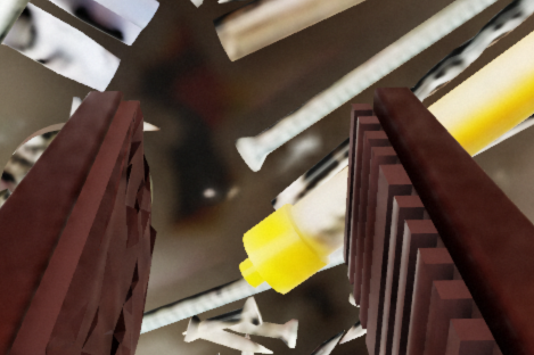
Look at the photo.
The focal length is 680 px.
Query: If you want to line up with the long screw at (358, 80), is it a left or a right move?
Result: Right.
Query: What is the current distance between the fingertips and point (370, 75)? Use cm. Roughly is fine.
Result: Roughly 6 cm.
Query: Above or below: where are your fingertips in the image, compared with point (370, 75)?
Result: Below.
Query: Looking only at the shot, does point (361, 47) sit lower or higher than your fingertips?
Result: Higher.
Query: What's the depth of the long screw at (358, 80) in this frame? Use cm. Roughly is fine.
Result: Roughly 13 cm.
